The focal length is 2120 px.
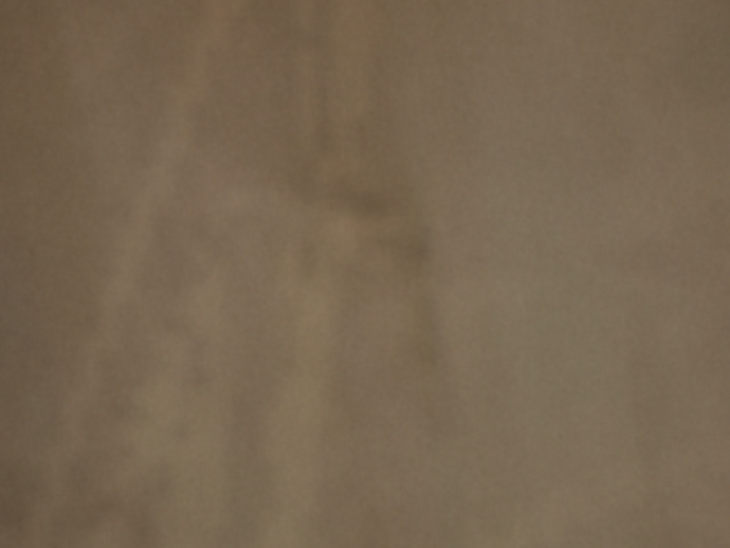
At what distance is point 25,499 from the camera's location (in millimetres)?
655

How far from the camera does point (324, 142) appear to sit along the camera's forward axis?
56.3 centimetres

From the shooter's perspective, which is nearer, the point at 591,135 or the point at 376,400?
the point at 591,135

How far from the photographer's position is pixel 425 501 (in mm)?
626

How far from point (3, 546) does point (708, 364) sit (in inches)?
9.24

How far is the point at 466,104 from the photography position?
1.802ft

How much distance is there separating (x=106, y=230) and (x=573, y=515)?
0.159 metres

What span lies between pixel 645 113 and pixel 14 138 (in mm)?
173

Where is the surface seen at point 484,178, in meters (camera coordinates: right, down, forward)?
(0.032, -0.025, 0.561)

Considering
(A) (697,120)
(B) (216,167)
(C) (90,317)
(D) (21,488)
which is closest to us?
(A) (697,120)

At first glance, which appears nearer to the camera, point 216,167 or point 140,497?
point 216,167

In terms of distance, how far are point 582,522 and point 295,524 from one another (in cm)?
8.7

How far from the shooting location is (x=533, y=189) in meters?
0.560

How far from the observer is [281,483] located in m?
0.633

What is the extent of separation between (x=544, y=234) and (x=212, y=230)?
9.2 cm

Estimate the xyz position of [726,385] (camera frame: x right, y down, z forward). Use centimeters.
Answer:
(9.9, 3.1, 58.3)

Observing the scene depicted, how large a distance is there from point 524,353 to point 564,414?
0.023 metres

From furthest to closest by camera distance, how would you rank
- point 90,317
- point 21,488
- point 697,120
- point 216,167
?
point 21,488, point 90,317, point 216,167, point 697,120

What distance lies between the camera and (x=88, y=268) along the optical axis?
601mm

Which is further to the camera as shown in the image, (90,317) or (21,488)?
(21,488)

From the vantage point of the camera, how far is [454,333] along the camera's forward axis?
59.0 cm

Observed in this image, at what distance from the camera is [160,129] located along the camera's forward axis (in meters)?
0.571

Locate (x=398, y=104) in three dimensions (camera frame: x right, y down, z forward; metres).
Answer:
(0.009, -0.044, 0.553)
